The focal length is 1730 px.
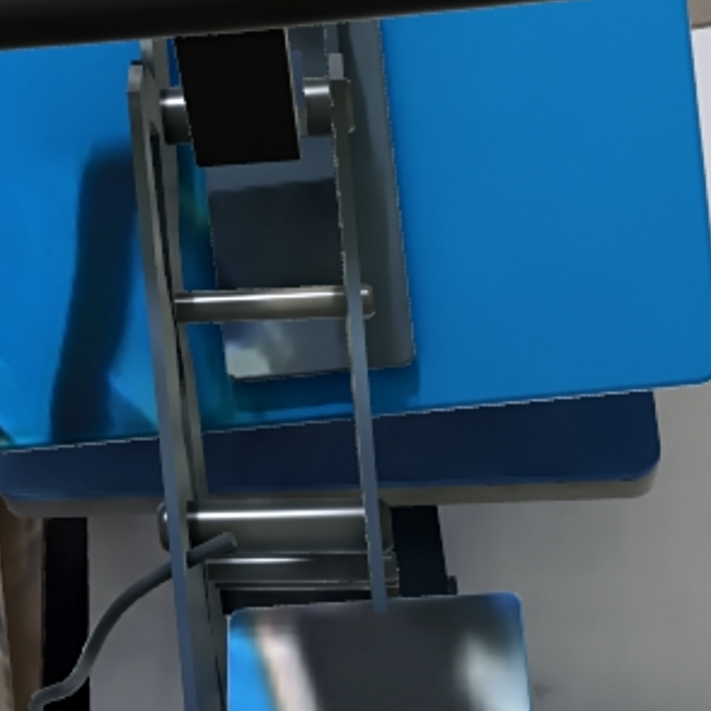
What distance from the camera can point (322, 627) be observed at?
0.723 metres

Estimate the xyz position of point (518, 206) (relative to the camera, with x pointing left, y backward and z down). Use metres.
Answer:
(-0.081, -0.868, -0.074)

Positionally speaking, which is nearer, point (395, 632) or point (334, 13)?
point (334, 13)

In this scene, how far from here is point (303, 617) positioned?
726 mm

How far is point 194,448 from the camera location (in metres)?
0.835

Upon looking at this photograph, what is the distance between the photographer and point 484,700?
0.699m

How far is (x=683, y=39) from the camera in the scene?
2.815 ft

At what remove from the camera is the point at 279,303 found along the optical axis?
80.0cm

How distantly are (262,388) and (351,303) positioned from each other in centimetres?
17.0

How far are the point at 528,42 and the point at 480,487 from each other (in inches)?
10.42

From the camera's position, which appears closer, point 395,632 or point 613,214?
point 395,632

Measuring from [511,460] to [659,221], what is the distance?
0.187 metres

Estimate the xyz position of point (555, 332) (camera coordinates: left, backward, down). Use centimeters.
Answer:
(-9.8, -87.1, -1.2)

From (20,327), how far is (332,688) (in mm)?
284

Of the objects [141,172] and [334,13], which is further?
[141,172]

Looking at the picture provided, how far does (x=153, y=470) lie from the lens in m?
1.007

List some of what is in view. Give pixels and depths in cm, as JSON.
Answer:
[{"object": "blue flat heat press", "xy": [264, 301], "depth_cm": 80.1}]

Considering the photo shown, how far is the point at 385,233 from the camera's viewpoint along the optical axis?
862 mm
